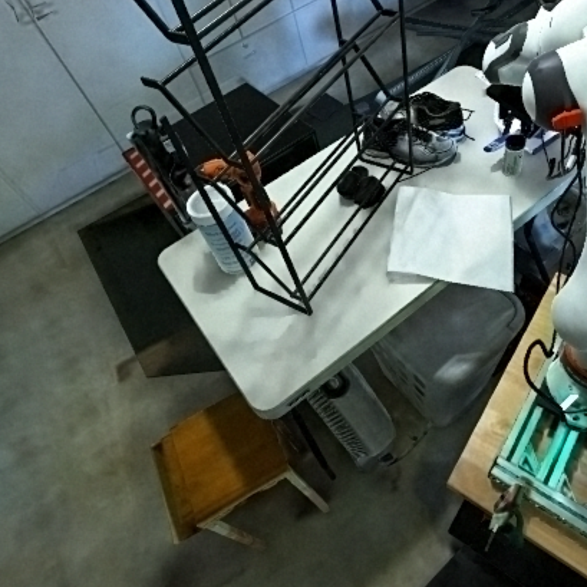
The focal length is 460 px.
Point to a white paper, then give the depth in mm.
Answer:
[442, 236], 1097 mm

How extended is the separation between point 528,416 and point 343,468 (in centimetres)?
91.8

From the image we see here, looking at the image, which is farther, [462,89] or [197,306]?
[462,89]

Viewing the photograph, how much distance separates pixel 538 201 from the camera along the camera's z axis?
3.579 ft

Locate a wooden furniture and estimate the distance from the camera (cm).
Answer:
(217, 480), 126.3 cm

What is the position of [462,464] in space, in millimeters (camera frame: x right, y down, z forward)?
(355, 356, 942)

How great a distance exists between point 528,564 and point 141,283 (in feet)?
6.77

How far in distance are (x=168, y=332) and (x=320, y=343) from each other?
1.39 metres

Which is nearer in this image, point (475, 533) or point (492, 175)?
point (492, 175)

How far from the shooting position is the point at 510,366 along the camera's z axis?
102.5cm

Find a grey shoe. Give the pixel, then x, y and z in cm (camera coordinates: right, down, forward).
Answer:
[424, 155], at (36.7, -38.7, 123.2)

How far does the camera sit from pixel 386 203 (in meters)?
1.22

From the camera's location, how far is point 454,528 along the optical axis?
1427mm

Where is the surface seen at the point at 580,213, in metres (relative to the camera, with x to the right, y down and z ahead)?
(0.986, -0.276, 1.462)

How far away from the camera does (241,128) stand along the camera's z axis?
7.244ft

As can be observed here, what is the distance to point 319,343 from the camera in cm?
103.3

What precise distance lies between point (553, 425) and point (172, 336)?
171.3 centimetres

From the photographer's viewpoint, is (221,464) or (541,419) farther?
(221,464)

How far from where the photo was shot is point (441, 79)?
147.5 cm

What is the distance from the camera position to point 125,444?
2.00m
